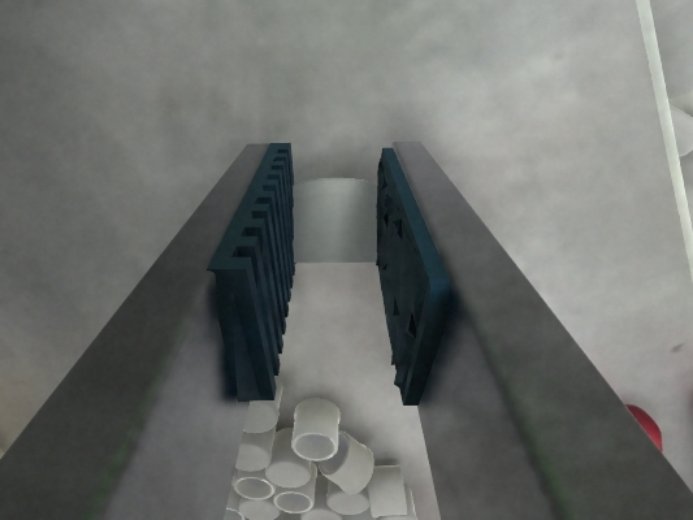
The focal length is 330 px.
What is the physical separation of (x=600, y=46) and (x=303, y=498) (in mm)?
207

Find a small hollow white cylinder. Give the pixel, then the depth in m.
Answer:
(255, 486), 0.157 m

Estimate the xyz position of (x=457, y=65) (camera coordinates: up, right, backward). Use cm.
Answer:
(5.1, 2.8, -8.8)

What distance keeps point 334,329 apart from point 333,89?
83mm

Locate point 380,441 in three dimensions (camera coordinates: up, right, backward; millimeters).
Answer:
(-87, 15, -159)

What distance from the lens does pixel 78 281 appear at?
11.6 centimetres

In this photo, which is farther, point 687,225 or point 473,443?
point 687,225

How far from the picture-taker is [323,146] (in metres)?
0.10

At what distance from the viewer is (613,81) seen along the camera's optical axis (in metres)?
0.09

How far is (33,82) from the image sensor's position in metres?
0.09

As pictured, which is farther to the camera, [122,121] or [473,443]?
[122,121]

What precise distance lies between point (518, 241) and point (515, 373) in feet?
0.33

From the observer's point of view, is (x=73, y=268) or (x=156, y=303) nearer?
(x=156, y=303)

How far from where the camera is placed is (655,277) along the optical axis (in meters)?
0.12

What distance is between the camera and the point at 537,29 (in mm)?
85

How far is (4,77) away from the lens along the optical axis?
8.5cm

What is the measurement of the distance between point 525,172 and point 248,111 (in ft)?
0.27

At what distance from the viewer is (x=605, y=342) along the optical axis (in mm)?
131
